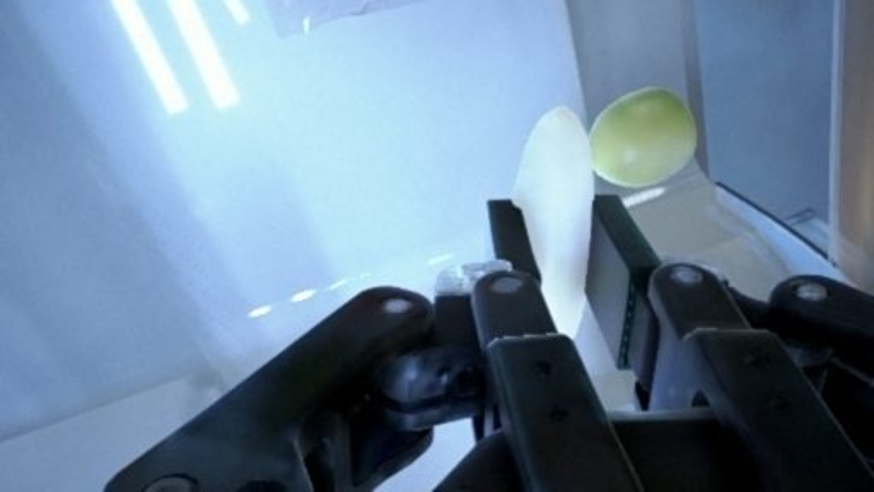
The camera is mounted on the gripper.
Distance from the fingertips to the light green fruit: 0.148 metres.
